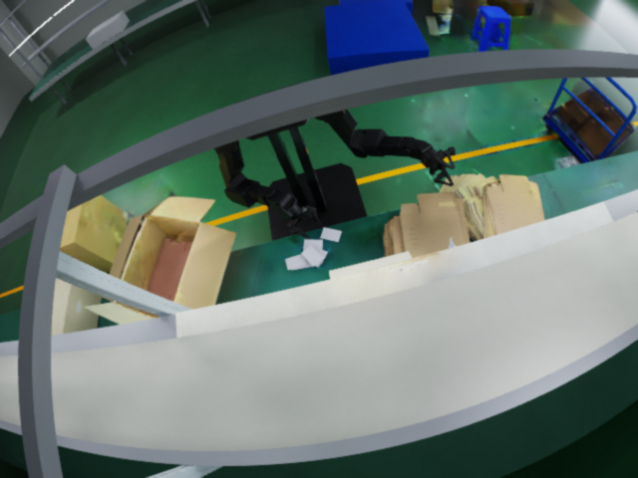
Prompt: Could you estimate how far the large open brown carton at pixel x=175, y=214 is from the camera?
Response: 131 cm

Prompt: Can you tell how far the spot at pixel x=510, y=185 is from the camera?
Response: 122 cm

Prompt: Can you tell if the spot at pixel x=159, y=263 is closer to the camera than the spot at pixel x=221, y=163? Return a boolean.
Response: false

